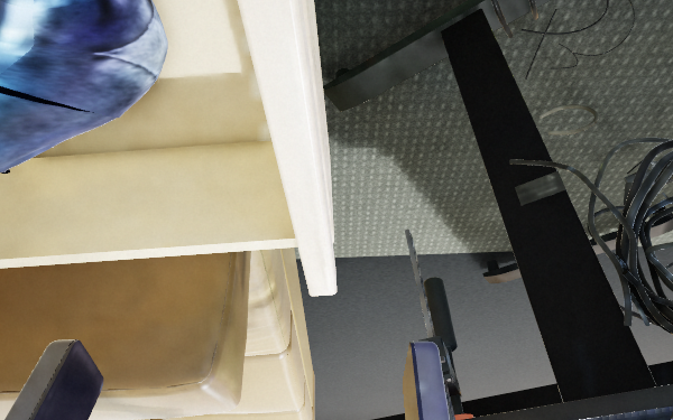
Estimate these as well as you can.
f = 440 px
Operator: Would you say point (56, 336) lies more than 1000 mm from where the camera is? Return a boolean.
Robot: False
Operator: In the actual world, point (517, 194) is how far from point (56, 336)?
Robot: 524 mm
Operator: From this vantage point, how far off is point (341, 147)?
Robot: 1131 mm
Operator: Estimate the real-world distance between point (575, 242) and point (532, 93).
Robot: 645 mm
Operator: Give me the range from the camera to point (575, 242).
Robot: 482 mm
